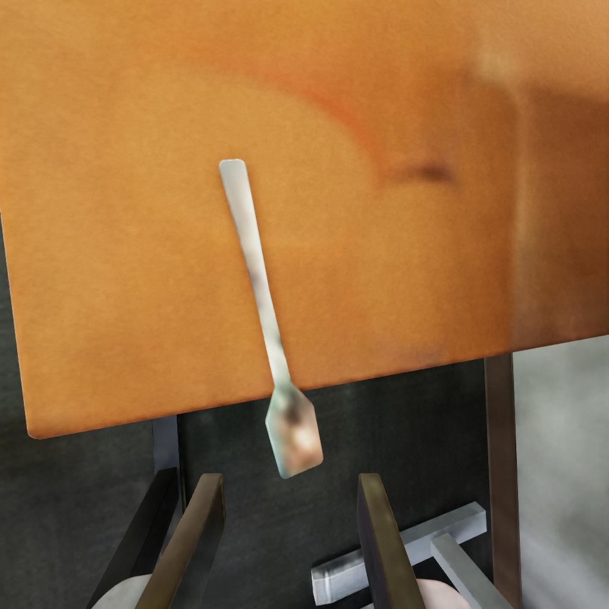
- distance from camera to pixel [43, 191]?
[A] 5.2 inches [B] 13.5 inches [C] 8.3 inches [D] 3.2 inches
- [D]
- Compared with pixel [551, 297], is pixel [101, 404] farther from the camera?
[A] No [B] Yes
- [A]
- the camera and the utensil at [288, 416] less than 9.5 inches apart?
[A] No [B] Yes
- [B]
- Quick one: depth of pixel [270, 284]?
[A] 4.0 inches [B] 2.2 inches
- [A]
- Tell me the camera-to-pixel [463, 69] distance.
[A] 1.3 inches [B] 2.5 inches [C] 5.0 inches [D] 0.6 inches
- [C]
